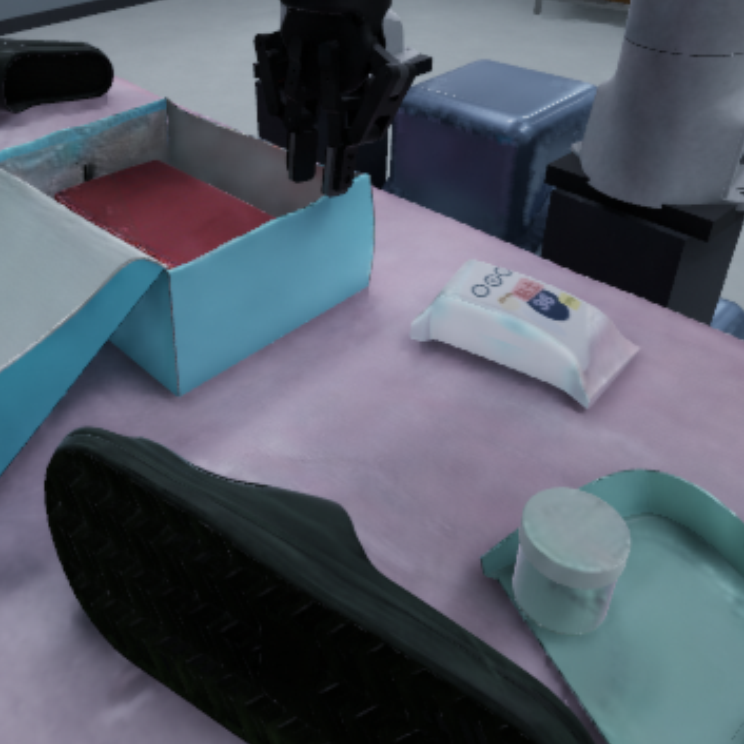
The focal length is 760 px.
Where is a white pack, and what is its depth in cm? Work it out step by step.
Pixel: (572, 346)
Opposite edges: (438, 294), (623, 368)
Apparent span = sqrt((623 - 438)**2 + (368 - 294)**2) = 199 px
Actual span ~ 13.6 cm
Depth = focal length * actual span / apparent span = 760 * 13.6 / 199 = 51.9 cm
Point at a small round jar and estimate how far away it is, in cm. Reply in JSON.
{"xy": [551, 610], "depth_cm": 36.2}
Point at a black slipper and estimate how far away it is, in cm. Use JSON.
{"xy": [218, 559], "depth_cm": 31.8}
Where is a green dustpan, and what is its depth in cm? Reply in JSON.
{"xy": [736, 633], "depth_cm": 36.6}
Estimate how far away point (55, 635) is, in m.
0.384
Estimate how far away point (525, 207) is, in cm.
91.3
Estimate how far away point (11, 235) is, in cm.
57.1
